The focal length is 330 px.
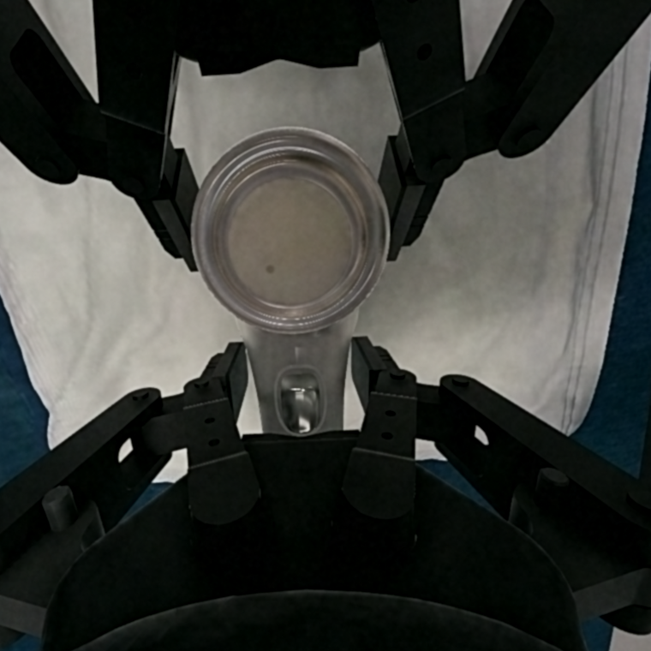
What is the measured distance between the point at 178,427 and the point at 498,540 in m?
0.088

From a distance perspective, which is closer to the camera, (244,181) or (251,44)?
(251,44)

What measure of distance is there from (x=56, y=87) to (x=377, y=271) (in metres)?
0.094

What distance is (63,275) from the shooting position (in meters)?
0.189

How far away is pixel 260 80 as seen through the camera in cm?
16.9

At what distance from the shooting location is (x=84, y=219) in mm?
180

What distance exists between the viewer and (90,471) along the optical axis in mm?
75

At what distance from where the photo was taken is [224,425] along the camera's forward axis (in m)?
0.079

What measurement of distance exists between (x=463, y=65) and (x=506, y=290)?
0.610 feet

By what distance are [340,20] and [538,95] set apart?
4.5 cm

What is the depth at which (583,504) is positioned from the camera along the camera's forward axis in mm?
71

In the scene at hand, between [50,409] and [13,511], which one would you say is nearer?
[13,511]

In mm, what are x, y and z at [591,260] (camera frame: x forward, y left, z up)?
(225, -164, 42)

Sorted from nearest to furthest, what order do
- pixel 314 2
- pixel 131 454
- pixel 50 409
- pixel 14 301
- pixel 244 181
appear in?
pixel 314 2, pixel 244 181, pixel 131 454, pixel 14 301, pixel 50 409

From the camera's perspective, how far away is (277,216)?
0.251ft

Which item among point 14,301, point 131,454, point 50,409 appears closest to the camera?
point 131,454

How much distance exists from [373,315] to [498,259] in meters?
0.083

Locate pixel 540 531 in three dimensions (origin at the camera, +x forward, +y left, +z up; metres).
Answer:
(0.070, -0.040, -0.039)

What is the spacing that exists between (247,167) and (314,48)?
0.028 metres

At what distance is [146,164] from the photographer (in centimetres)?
7.5

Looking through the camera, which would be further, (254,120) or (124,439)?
(254,120)

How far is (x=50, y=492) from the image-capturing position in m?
0.064

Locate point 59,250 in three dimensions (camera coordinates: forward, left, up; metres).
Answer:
(0.184, 0.164, 0.046)
